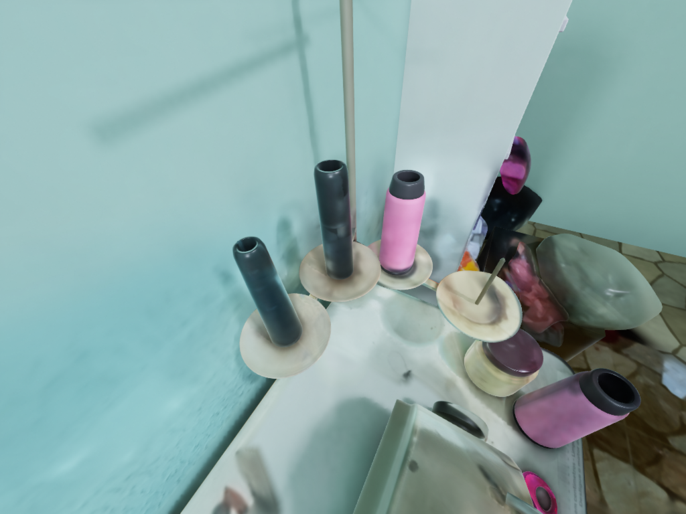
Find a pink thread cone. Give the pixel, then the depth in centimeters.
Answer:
[556, 407], 32.1 centimeters

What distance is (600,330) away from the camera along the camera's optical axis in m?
0.901

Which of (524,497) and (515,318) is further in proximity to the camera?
(515,318)

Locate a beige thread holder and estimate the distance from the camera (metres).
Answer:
(465, 301), 0.394 metres

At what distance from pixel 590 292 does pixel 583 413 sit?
30.23 inches

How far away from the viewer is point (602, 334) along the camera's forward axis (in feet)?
2.927

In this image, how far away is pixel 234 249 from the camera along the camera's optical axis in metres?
0.223

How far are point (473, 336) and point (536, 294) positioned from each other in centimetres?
81.9

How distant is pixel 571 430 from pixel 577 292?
761 mm

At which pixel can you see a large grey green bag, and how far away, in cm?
[611, 286], 79.3 cm

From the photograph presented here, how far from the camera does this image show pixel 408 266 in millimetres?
411

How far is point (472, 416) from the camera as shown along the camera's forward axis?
32.5cm

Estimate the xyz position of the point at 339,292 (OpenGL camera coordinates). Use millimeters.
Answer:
(-4, -52, -351)

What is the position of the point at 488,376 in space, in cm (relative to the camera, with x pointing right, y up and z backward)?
(23.5, -19.4, -39.5)

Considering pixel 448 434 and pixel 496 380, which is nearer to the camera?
pixel 448 434

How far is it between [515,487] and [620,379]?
0.632ft

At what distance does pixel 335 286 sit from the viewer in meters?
0.360

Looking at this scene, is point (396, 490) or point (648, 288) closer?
point (396, 490)

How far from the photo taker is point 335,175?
253 mm

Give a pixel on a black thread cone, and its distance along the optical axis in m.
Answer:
(341, 241), 0.315 m

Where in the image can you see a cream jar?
[475,352]

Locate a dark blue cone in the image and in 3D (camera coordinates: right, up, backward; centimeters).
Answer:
(274,296), at (-7.4, -4.3, -26.2)

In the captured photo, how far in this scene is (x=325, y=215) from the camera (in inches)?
11.35
